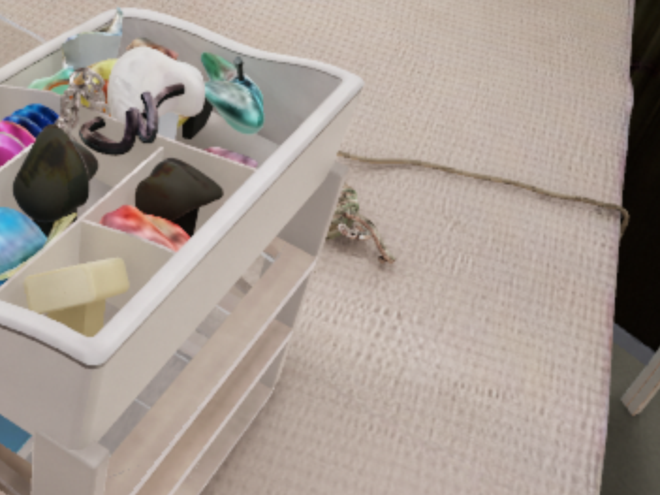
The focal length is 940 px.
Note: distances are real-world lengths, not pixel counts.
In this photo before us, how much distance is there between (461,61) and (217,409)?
55.0 cm

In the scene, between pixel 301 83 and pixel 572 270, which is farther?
pixel 572 270

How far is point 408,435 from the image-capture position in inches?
24.02

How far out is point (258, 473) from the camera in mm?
564

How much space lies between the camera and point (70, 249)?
365mm

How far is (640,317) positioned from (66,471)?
1401 mm

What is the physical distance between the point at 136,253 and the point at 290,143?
84 mm

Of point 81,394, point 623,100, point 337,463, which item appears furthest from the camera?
point 623,100

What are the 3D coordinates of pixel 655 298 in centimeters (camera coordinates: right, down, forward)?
(51.5, 8.0, 156.5)

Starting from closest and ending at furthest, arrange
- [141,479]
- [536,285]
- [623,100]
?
[141,479]
[536,285]
[623,100]

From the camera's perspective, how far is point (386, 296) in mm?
691

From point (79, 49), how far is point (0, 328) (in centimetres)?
19.3

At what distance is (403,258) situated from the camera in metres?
0.72

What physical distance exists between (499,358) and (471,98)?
313 mm

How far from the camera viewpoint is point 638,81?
1457 mm

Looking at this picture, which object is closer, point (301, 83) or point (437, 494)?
point (301, 83)

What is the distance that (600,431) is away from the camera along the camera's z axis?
2.150 ft

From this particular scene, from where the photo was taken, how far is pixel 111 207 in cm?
38.3

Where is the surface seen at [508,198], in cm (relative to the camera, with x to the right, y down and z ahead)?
(14.8, -4.1, 80.7)

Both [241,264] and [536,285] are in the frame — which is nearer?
[241,264]

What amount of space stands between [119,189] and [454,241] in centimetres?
41.4

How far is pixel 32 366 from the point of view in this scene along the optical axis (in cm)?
31.3

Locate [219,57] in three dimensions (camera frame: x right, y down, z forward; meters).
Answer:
(-0.055, -0.094, 0.461)
